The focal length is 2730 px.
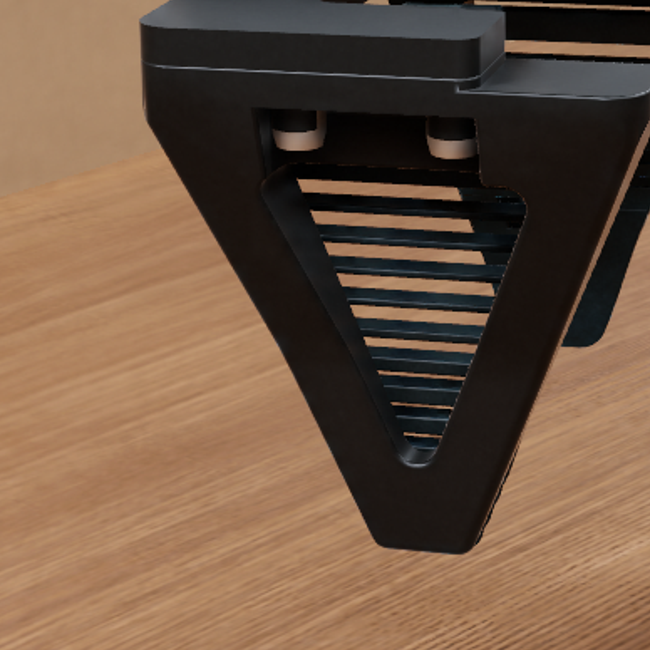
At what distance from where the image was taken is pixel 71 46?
83.9 centimetres

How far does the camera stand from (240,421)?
66.6 cm

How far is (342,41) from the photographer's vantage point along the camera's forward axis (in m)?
0.35

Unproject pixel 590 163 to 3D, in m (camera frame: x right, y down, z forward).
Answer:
(0.034, -0.020, 0.347)

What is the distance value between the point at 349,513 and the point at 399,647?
6.5 cm

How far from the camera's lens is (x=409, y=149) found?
361 mm

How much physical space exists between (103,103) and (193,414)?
0.21m

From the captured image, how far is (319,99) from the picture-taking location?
35.2 centimetres

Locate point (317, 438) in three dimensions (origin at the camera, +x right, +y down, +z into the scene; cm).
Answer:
(-0.2, 2.7, 65.5)

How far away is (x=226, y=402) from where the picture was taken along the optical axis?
67.7 centimetres

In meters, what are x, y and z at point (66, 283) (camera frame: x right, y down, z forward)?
(-0.072, -0.011, 0.761)

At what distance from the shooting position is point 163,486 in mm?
632

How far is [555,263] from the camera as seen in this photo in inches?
14.10

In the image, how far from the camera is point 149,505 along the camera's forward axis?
0.62m

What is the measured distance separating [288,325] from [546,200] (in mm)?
45
